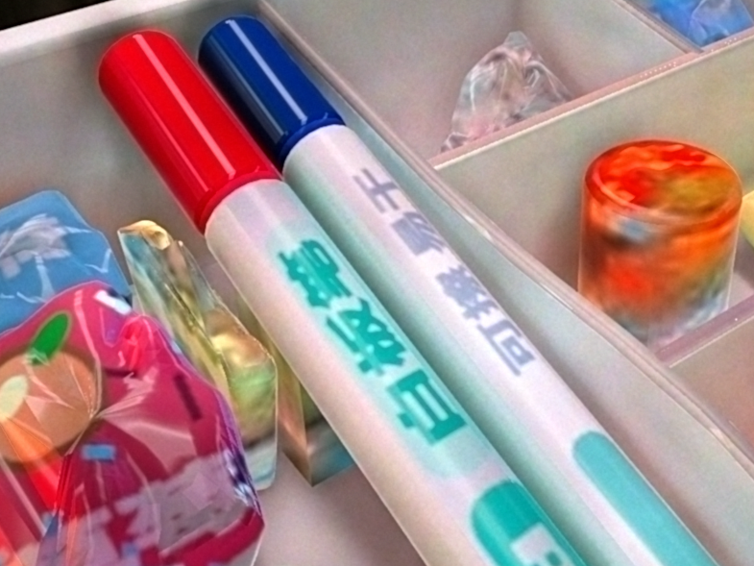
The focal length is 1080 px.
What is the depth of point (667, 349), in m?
0.130
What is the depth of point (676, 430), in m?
0.127
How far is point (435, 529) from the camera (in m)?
0.122
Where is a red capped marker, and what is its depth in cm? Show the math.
Location: (359, 369)
Endpoints: (346, 449), (438, 377)
Size in the image = √((438 - 346)² + (449 - 377)²) = 117 px
True size ≈ 1.4 cm
Depth = focal length · true size / size in the image = 1080 · 1.4 / 117 = 12.9 cm
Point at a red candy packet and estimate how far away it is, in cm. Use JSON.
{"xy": [101, 401], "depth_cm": 12.9}
